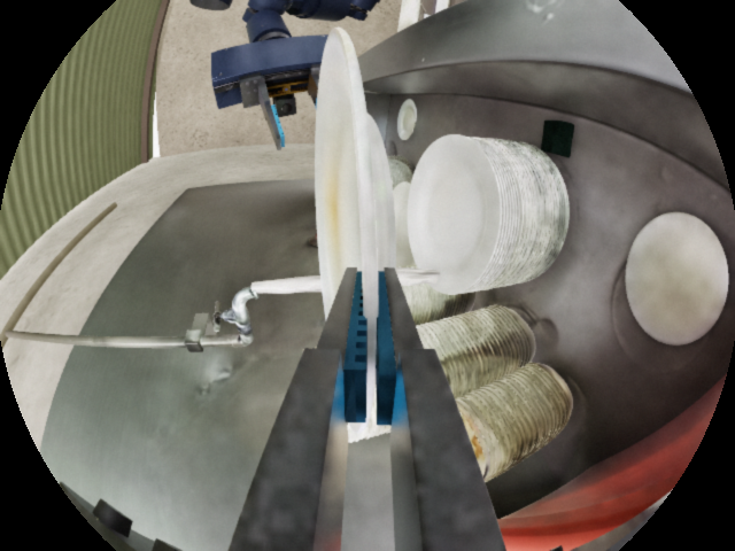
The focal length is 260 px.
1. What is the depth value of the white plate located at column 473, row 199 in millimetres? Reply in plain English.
From where the picture was taken, the white plate located at column 473, row 199 is about 329 mm away.
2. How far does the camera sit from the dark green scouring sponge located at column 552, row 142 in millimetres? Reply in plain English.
The camera is separated from the dark green scouring sponge located at column 552, row 142 by 282 mm.
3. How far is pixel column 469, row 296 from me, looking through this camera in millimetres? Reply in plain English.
The distance from the camera to pixel column 469, row 296 is 477 mm.
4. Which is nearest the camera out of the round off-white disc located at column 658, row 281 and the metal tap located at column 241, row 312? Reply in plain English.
Of the metal tap located at column 241, row 312 and the round off-white disc located at column 658, row 281, the one nearer the lens is the round off-white disc.
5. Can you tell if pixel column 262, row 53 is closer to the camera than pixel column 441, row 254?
Yes
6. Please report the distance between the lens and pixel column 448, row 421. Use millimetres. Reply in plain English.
The depth of pixel column 448, row 421 is 25 mm.
